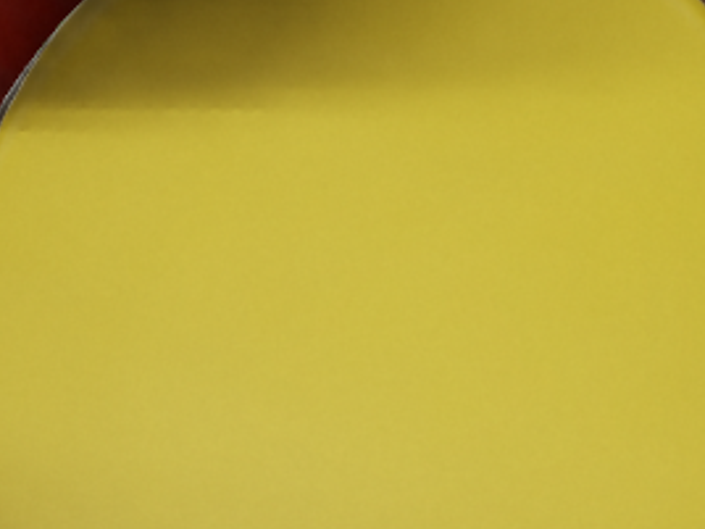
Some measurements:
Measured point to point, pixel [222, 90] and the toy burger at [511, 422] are 2.9cm apart.
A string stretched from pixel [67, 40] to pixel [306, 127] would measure 1.5cm.
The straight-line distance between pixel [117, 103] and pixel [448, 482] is 3.3cm.
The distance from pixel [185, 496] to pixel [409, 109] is 3.1cm.
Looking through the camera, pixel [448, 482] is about 8.9cm away.
